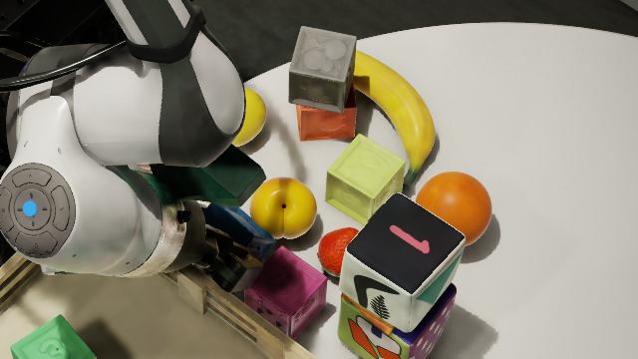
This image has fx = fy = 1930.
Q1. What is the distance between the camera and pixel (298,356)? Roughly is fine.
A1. 169 centimetres

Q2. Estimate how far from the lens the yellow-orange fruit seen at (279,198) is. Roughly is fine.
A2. 177 centimetres

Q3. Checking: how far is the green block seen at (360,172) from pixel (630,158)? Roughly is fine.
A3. 28 centimetres

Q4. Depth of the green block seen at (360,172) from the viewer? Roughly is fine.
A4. 180 centimetres

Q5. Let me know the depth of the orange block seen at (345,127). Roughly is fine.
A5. 187 centimetres

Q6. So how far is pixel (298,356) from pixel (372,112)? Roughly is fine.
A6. 31 centimetres

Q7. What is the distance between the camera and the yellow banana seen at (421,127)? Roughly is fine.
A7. 184 centimetres

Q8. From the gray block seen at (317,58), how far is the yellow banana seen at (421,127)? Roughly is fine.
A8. 13 centimetres

